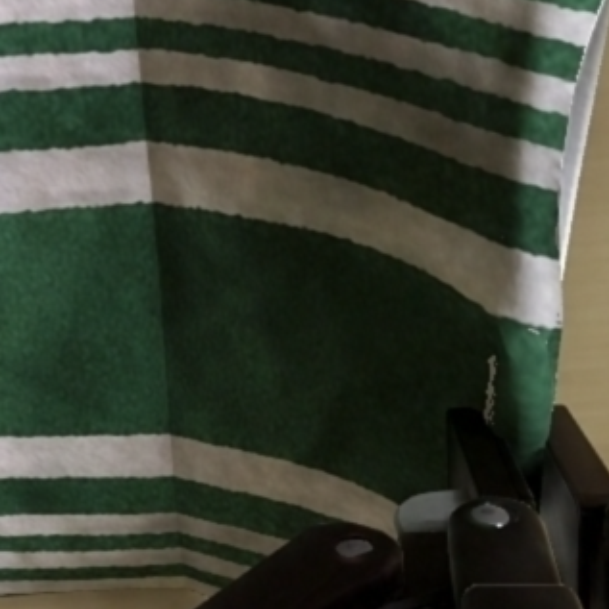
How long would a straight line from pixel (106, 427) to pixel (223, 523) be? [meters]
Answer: 0.035 meters
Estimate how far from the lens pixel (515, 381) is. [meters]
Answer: 0.149 meters
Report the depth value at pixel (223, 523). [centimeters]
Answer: 22.5 centimeters
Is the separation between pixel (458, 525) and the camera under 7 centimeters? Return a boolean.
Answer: false
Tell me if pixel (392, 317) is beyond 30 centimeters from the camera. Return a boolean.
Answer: false
